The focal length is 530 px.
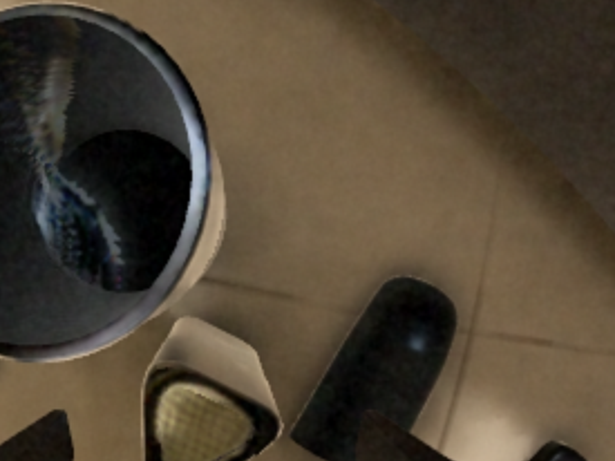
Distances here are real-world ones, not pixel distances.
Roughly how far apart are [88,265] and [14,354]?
76 millimetres

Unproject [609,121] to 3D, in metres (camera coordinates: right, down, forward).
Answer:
(0.087, -0.029, 0.133)

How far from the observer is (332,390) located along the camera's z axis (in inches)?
7.76

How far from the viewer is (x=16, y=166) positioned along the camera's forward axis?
103 mm

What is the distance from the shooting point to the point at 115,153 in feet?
0.433

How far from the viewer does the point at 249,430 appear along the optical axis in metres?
0.121

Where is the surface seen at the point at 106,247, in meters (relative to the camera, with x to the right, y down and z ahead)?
(-0.052, 0.005, 0.131)

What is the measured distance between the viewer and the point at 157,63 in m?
0.061

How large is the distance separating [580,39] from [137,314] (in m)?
0.120

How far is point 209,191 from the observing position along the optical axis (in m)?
0.063

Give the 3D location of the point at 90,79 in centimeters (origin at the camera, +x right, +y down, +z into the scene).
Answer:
(-3.9, -2.8, 8.8)

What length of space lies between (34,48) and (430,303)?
0.168m

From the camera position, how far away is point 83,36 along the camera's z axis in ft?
0.218

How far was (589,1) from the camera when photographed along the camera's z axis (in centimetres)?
10.3

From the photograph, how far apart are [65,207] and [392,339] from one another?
125 mm

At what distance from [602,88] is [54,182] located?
14.9cm

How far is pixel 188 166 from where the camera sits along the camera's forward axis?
135 mm
